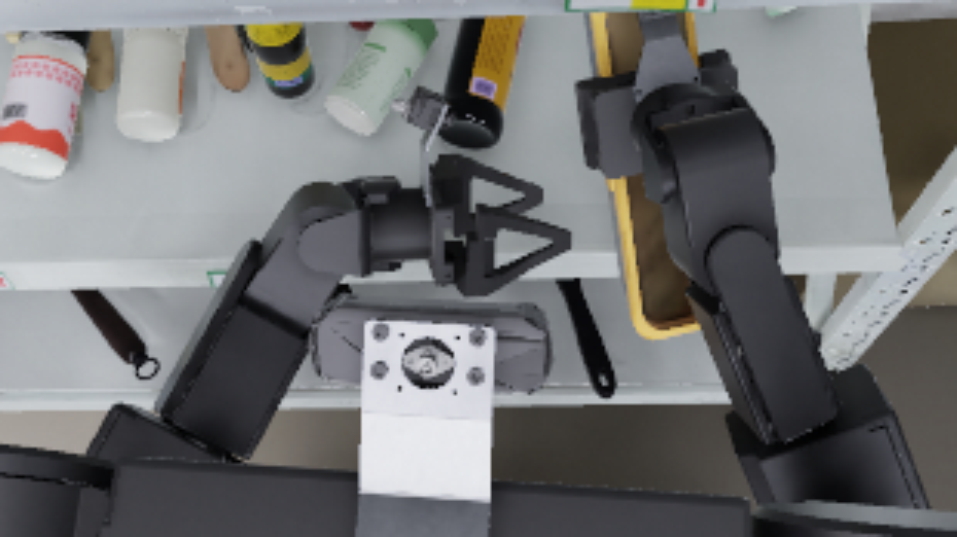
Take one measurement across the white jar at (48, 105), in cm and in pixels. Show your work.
Physical span ≈ 6.3 cm
Edge pixels: (3, 97), (76, 111)
Apparent span = sqrt((76 - 3)^2 + (111 - 97)^2) = 74 px
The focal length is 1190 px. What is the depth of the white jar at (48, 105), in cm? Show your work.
Depth = focal length * physical span / apparent span = 1190 * 6.3 / 74 = 101.3 cm
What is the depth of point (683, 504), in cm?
47.4
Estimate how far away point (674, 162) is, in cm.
73.4
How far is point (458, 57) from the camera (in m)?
1.060
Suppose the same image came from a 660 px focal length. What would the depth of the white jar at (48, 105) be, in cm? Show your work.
Depth = focal length * physical span / apparent span = 660 * 6.3 / 74 = 56.2 cm
